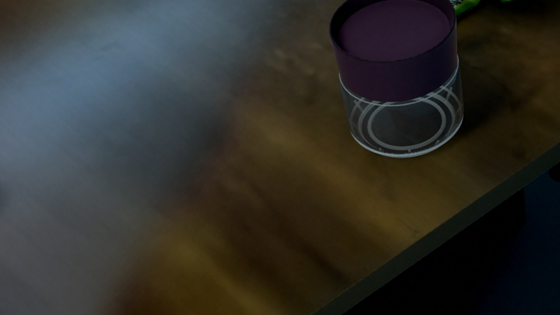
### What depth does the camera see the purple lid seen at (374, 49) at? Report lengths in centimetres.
113.0

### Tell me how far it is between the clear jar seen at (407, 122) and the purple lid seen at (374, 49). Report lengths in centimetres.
5.9

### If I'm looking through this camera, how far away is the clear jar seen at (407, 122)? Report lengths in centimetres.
113.6

